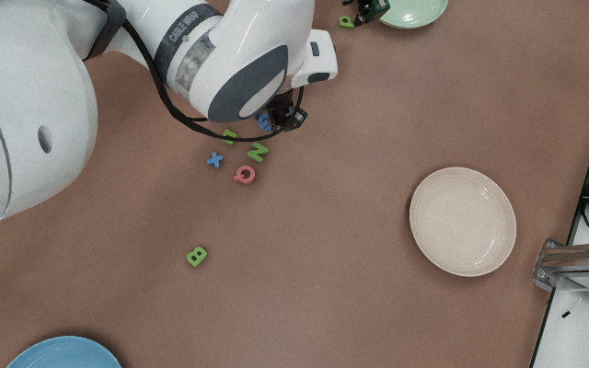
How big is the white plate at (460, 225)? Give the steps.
Actual span ≈ 19.8 cm
Opposite edges: (422, 181), (503, 262)
Apparent span = √((503 - 422)² + (262 - 181)²) = 115 px
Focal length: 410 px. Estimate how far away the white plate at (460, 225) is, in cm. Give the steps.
Distance from the camera = focal length · actual span / apparent span = 410 · 19.8 / 115 = 70.6 cm
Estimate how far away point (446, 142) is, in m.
0.802
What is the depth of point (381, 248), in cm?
73.4
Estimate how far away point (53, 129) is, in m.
0.223
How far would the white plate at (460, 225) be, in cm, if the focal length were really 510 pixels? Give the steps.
Distance from the camera = focal length · actual span / apparent span = 510 · 19.8 / 115 = 87.8 cm
